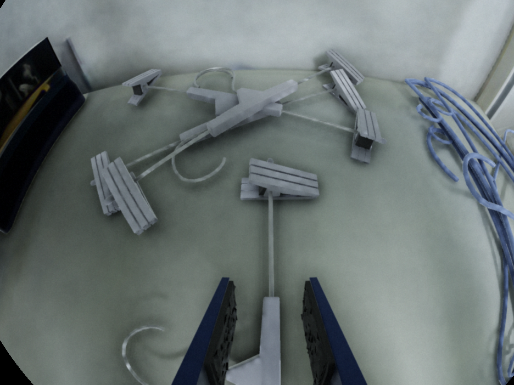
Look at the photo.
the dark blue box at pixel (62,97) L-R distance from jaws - left 299 mm
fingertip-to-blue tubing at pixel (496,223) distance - 226 mm
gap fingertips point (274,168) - 86 mm
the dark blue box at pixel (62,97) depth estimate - 200 mm
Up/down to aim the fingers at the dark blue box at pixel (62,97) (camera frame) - up
